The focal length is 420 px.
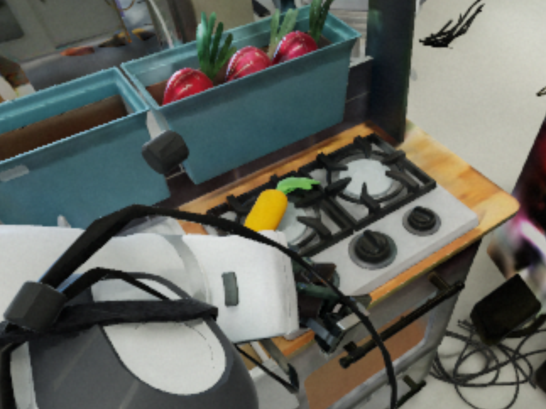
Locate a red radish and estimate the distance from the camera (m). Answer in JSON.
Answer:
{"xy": [291, 44], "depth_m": 0.556}

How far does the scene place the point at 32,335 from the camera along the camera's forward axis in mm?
147

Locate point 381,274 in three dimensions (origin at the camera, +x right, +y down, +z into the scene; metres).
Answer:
(0.131, 0.089, 0.465)

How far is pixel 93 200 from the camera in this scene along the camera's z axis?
0.511 metres

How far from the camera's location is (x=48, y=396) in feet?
0.465

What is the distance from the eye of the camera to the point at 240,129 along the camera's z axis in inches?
21.89

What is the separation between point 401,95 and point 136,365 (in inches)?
22.11

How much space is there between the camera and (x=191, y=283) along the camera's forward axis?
0.818 feet

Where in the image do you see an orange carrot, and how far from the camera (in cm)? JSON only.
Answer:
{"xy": [267, 205], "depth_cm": 49.8}

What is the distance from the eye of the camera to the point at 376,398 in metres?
0.725

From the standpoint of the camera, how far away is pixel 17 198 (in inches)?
18.45

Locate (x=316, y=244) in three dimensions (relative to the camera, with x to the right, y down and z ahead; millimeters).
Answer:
(59, 58, 499)

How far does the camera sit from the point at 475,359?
919 millimetres
